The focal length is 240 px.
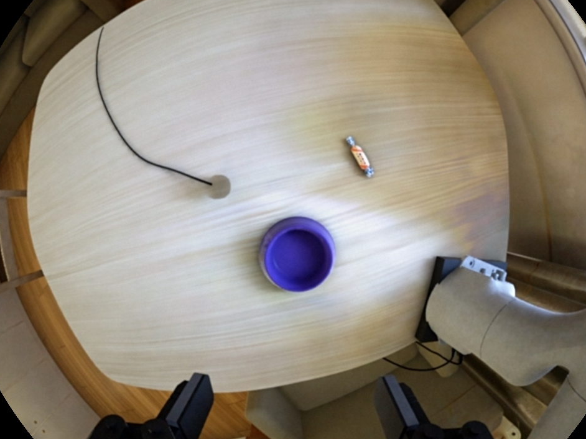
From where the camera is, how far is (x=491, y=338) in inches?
8.38

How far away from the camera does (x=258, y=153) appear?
0.356 metres

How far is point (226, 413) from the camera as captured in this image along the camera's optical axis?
1.206 m

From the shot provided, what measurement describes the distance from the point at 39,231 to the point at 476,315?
2.957ft

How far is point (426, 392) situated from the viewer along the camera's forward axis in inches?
22.64

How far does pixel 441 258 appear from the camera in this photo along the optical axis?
364 millimetres

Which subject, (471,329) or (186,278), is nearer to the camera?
(471,329)

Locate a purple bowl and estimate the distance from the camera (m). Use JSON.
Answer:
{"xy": [283, 255], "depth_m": 0.366}

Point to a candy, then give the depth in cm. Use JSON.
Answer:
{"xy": [357, 154], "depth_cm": 34.6}

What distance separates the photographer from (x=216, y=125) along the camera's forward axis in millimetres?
349

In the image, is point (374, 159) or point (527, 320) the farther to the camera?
point (374, 159)

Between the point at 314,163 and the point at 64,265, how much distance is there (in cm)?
58.2

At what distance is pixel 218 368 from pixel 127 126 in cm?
48.6

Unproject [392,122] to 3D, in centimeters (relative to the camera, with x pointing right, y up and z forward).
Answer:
(16.9, 16.7, 35.9)

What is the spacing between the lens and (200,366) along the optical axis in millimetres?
384

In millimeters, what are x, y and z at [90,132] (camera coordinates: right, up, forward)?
(-410, 174, 336)

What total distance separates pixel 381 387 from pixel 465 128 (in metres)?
0.484

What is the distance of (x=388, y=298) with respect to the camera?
0.385 m

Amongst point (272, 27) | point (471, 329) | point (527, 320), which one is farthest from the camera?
point (272, 27)

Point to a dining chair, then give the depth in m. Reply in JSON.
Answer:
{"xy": [36, 275], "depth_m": 0.579}
